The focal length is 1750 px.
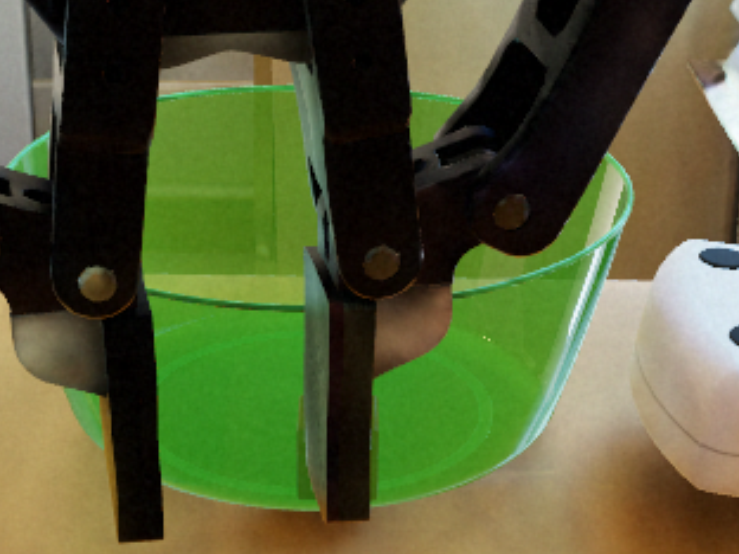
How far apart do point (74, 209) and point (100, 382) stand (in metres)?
0.03

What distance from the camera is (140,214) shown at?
233mm

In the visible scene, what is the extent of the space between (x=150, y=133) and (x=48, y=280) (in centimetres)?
2.9

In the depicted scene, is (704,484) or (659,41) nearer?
(659,41)

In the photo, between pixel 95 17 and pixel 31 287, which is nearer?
pixel 95 17

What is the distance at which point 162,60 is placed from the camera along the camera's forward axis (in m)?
0.23

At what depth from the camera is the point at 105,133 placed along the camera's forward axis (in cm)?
22.4

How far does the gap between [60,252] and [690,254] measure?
142 millimetres

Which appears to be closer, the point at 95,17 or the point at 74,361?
the point at 95,17

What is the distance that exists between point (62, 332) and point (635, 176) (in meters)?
1.50

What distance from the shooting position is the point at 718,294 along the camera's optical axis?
31.5 centimetres

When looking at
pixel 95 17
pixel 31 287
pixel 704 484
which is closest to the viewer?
pixel 95 17

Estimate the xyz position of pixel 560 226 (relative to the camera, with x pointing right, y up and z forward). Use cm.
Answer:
(2.7, 0.7, 24.5)

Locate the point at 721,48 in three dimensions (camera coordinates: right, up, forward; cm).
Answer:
(33.1, 21.5, 166.9)

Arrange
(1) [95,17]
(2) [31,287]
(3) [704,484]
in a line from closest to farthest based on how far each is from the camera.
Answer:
(1) [95,17] → (2) [31,287] → (3) [704,484]

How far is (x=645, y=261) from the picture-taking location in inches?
68.87

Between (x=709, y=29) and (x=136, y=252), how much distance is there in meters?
1.49

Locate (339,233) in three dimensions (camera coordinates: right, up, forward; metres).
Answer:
(-0.004, 0.006, 0.240)

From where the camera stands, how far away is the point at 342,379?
0.823 ft

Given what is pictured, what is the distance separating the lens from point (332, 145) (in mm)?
234

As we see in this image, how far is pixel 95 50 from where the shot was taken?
0.22m

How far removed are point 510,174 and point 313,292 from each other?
3.7 centimetres

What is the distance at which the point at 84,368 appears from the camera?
247 millimetres
